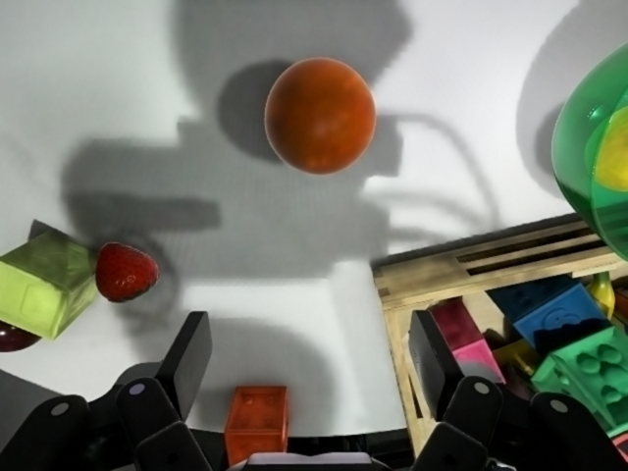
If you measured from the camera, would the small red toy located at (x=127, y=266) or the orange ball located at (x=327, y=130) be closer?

Pretty sure it's the orange ball.

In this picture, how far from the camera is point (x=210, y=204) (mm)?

It's about 278mm away.

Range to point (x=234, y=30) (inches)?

It's 9.0in away.

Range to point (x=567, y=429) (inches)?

Somewhere near 3.4in.

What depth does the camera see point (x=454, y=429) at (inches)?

Estimated at 3.2in.

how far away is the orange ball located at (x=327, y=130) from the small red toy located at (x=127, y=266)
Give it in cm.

About 18.9cm.

